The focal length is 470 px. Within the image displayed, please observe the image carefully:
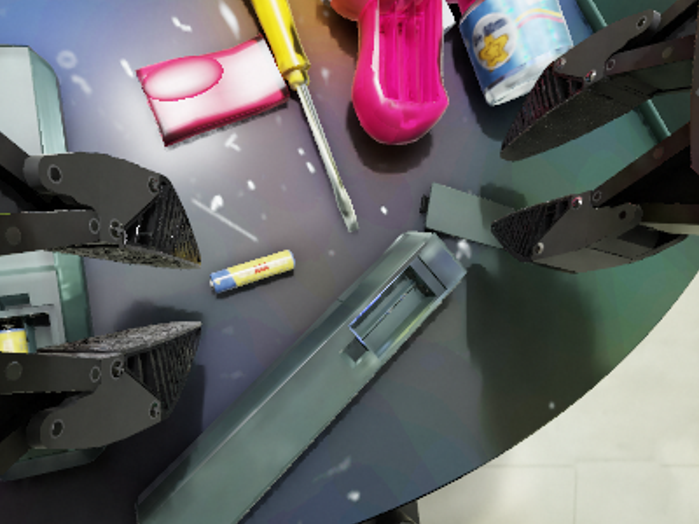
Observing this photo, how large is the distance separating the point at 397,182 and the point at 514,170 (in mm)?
84

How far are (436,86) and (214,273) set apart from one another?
15.3 centimetres

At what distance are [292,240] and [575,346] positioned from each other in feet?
0.659

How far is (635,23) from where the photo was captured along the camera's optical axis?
0.593 feet

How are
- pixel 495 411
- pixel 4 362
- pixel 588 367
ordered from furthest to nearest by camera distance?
pixel 588 367 → pixel 495 411 → pixel 4 362

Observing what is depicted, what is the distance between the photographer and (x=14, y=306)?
0.199m

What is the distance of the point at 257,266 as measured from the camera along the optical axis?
0.788 ft

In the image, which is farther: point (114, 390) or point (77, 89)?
point (77, 89)

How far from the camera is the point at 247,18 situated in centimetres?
26.5

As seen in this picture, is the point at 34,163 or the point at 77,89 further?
the point at 77,89

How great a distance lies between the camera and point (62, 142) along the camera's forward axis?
0.719ft

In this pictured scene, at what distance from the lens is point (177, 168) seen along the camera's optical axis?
24.4cm

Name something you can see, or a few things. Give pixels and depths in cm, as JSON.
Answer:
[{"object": "yellow battery", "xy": [276, 264], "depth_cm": 24.3}, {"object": "red rectangular block", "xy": [179, 93], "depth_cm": 24.0}, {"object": "blue cylindrical container", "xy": [523, 14], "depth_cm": 26.1}, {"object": "grey rectangular slab", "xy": [460, 220], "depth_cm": 28.8}, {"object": "slim dark remote", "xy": [207, 482], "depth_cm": 21.0}, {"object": "yellow handled screwdriver", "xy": [269, 0], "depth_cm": 25.1}]

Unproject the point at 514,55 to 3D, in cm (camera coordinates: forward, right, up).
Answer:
(26.5, 9.1, 11.2)

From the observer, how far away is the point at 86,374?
0.114 metres

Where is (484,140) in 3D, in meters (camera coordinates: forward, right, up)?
(0.305, 0.087, 0.076)

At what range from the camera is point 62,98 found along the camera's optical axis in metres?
0.231

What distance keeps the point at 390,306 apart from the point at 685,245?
249 mm
